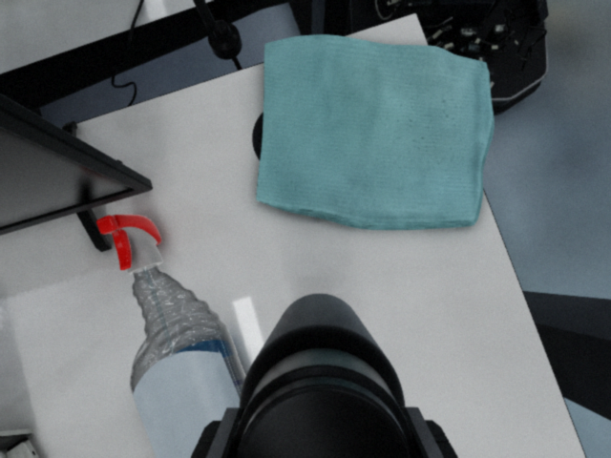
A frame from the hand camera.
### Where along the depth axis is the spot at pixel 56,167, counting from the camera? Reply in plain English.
Its depth is about 32.1 cm.

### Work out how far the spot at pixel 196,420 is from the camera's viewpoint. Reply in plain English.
Around 39.8 cm.

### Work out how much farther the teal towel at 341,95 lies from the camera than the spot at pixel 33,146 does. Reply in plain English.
Looks like 20.8 cm.

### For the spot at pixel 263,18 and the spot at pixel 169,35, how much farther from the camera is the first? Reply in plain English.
About 61.0 cm further away.

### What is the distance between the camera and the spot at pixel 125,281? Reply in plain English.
Close to 48.2 cm.

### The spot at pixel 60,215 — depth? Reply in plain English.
Somewhere near 44.0 cm.

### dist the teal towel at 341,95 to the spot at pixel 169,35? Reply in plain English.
About 40.3 cm.

